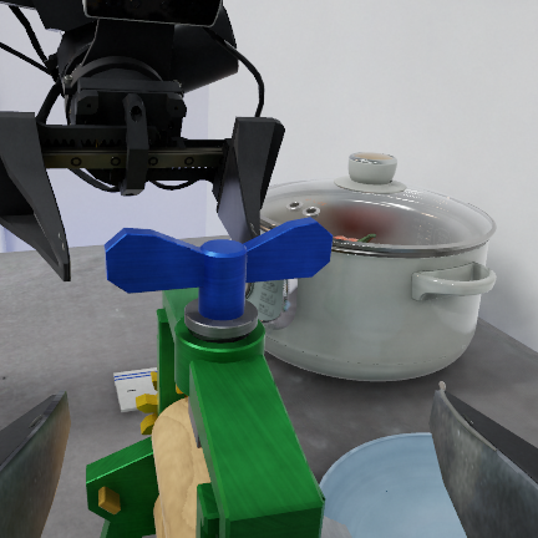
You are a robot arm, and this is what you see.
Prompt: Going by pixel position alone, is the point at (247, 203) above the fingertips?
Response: Yes.

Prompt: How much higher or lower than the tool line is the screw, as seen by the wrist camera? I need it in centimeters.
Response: Up: 2.0 cm.

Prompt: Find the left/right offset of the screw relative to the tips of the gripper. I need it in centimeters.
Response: Right: 0.8 cm.

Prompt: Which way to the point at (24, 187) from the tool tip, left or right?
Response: Left.

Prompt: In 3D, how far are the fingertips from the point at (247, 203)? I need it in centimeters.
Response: About 14.8 cm.

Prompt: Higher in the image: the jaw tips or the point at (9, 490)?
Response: The jaw tips.

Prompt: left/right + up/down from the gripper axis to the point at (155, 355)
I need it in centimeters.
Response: Left: 7.8 cm, down: 20.7 cm.

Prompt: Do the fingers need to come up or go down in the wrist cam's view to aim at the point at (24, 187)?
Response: Up.

